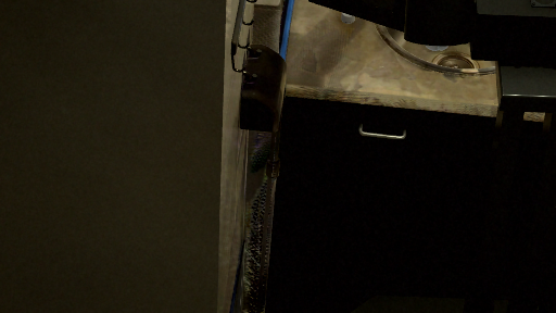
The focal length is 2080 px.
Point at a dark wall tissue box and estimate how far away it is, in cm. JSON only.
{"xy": [260, 65], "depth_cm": 429.8}
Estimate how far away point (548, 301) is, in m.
4.85
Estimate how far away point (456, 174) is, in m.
4.64
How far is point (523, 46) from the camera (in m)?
3.97
